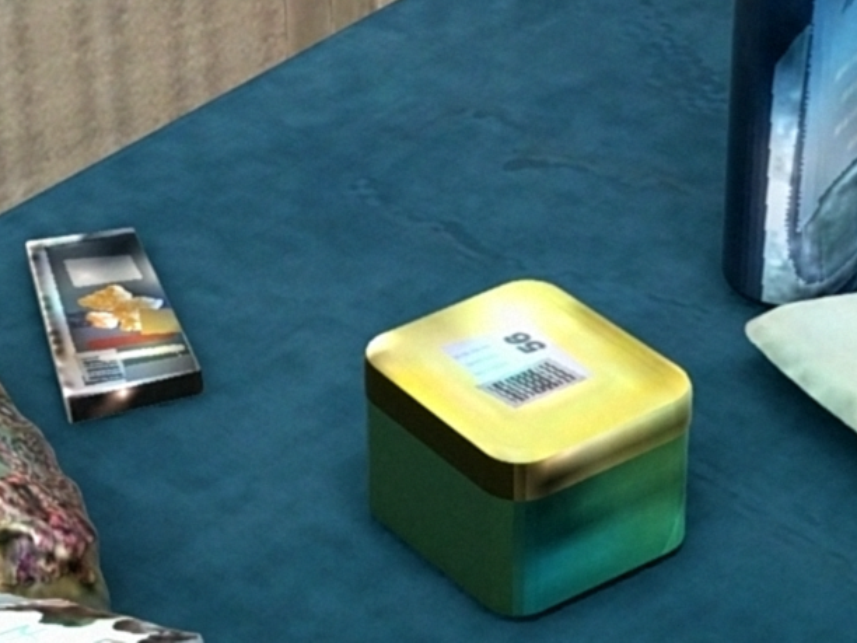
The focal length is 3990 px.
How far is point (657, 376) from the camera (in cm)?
116.3
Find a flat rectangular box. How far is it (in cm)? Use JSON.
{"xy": [105, 374], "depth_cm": 125.0}
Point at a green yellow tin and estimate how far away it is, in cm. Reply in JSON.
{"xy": [537, 541], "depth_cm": 114.3}
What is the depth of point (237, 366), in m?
1.270
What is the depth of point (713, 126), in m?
1.392
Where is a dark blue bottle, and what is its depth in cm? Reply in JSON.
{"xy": [819, 201], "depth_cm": 126.8}
